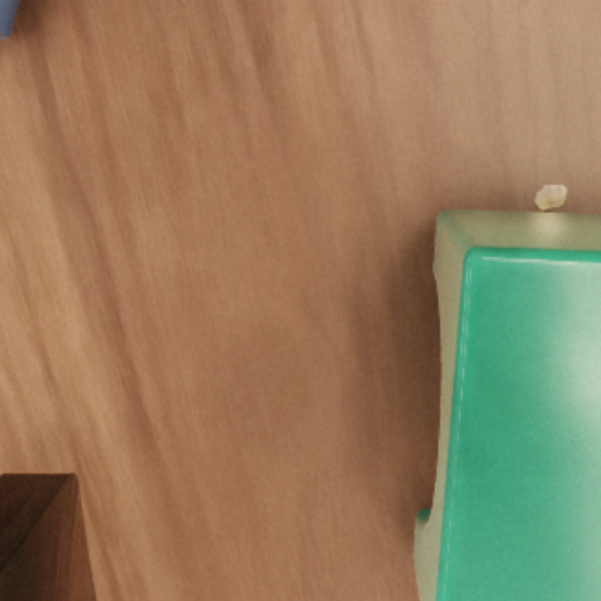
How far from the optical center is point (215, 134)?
113 mm

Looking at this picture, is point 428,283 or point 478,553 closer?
point 478,553

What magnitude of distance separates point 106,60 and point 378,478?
7.5cm

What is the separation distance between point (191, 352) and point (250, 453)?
0.064 ft

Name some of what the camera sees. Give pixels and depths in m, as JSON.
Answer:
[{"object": "green arch block", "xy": [561, 300], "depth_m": 0.085}]

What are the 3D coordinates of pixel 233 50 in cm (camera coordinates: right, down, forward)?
(-0.9, -3.4, 11.0)

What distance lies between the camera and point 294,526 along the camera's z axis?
129 millimetres

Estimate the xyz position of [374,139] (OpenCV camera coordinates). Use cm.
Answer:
(1.1, -2.3, 11.1)

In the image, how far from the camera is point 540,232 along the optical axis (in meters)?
0.095

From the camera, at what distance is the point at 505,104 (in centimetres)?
10.9

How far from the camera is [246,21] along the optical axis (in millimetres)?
109

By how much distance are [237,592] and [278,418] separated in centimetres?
3.4

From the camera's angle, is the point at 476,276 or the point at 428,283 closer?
the point at 476,276

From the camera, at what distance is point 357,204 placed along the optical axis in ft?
0.374

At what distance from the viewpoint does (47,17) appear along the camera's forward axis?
110 mm

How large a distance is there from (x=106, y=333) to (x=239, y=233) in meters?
0.026

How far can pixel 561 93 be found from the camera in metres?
0.108
